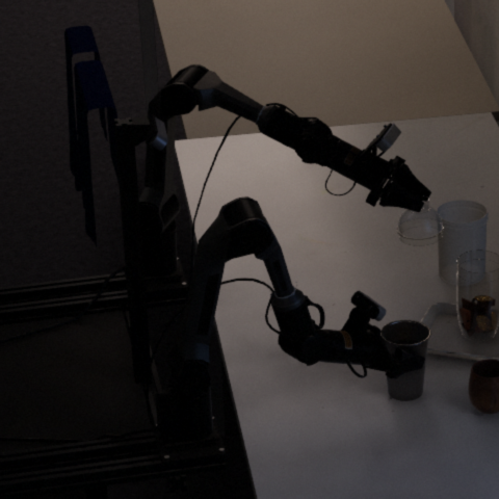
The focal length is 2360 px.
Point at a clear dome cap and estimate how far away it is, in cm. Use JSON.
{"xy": [423, 225], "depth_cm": 430.4}
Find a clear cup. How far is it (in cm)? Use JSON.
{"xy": [480, 276], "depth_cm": 428.4}
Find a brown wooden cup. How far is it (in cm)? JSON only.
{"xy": [496, 392], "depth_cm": 411.3}
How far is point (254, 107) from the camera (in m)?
4.323
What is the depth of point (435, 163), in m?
5.037
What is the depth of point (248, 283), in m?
4.582
